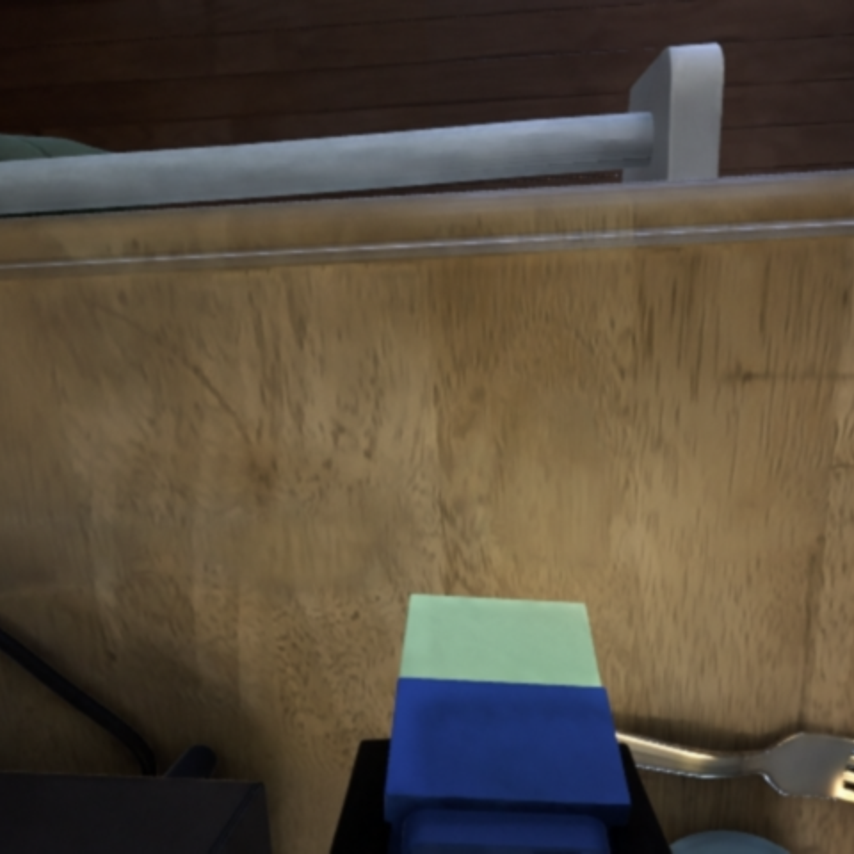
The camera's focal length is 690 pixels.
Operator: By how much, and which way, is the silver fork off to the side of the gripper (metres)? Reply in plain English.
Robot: 0.114 m to the right or so.
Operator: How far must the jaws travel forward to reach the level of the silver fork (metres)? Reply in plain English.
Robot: 0.126 m more.
